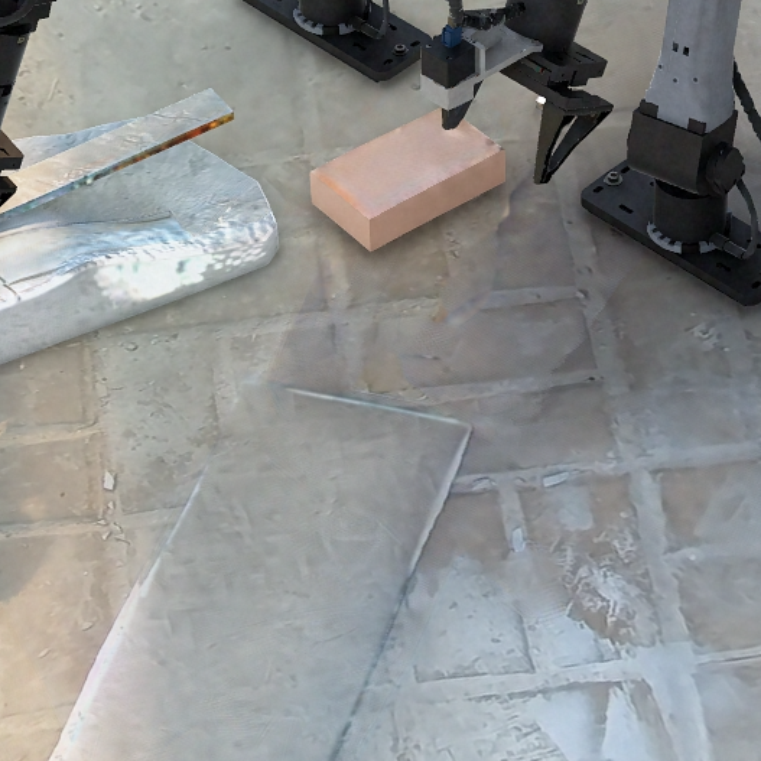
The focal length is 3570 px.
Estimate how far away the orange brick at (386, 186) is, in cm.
314.4
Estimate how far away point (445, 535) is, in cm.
285.2
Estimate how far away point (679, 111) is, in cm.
293.1
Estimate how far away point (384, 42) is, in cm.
327.4
